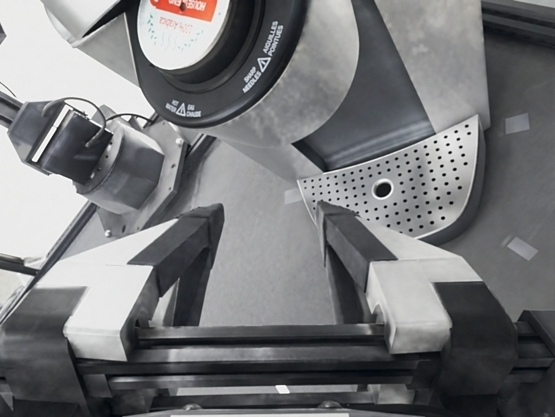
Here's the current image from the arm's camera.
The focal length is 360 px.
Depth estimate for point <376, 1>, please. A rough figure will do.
~21cm
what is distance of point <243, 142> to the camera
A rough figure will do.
~19cm
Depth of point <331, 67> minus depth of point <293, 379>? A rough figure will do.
~8cm
